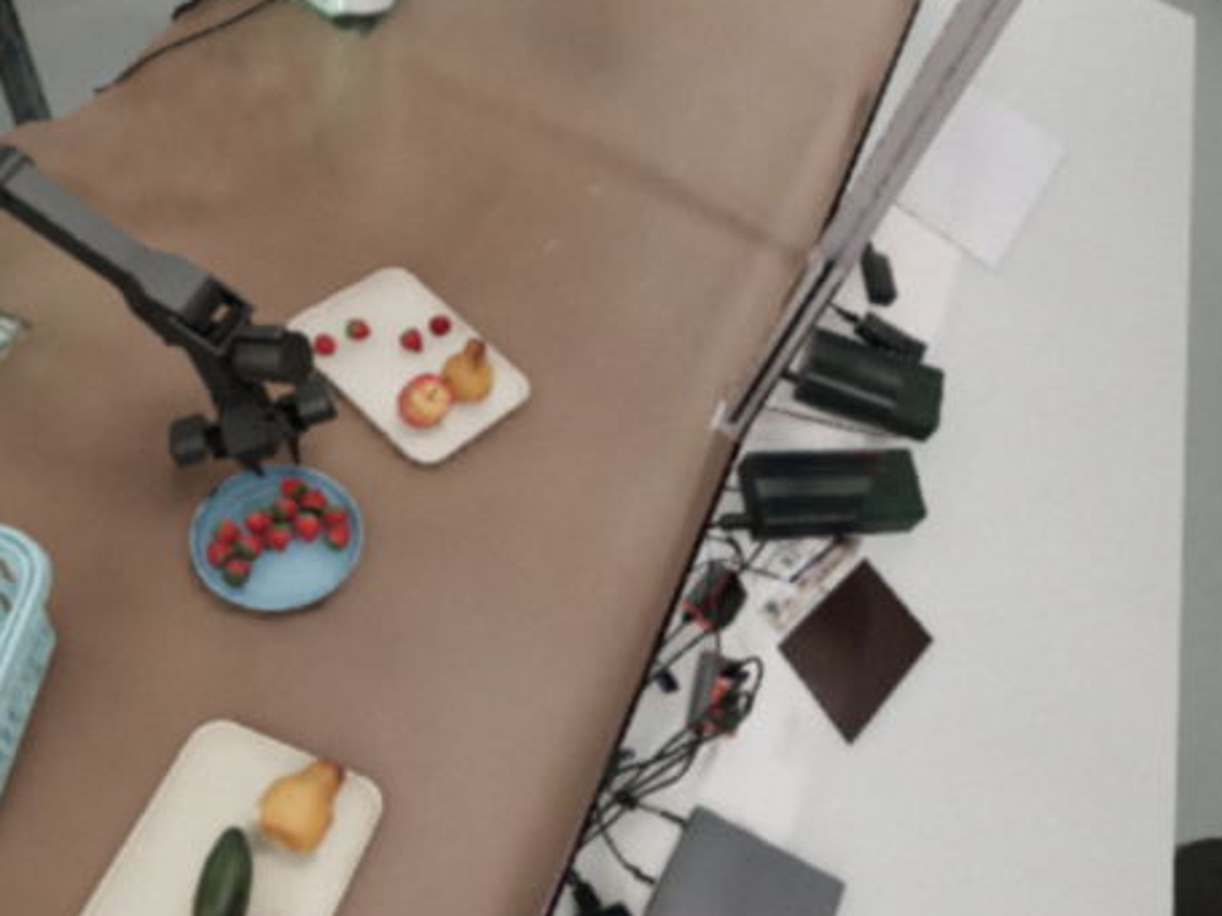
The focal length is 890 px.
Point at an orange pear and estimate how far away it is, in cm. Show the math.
Pixel: (286, 801)
Edge pixels: (268, 784), (333, 816)
Size in the image = √((333 - 268)² + (816 - 784)²) = 72 px
Real size ≈ 7.5 cm
Depth = focal length × real size / size in the image = 890 × 7.5 / 72 = 92.7 cm
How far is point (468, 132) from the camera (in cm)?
157.3
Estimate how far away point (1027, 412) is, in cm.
155.9
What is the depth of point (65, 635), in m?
0.999
